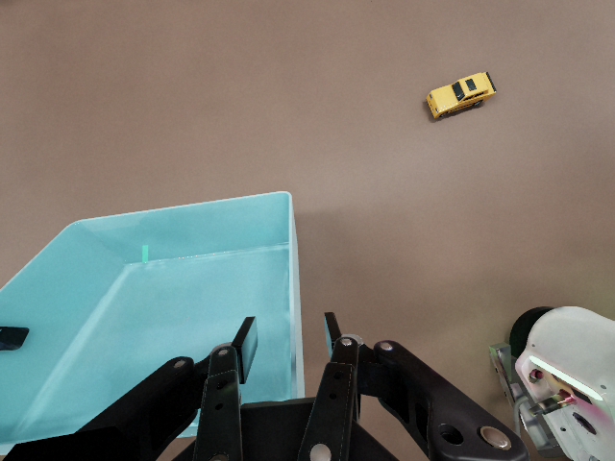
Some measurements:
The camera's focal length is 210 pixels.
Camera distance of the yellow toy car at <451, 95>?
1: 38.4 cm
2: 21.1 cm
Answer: 1
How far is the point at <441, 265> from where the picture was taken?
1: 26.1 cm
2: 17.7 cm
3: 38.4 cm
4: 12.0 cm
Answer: 3
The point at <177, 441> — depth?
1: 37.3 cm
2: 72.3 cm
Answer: 1
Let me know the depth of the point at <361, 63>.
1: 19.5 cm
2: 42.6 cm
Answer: 2
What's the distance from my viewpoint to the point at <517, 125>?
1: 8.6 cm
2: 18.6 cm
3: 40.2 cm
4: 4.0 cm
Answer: 3
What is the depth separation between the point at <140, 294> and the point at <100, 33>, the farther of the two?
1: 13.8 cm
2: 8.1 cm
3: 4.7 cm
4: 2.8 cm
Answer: 1
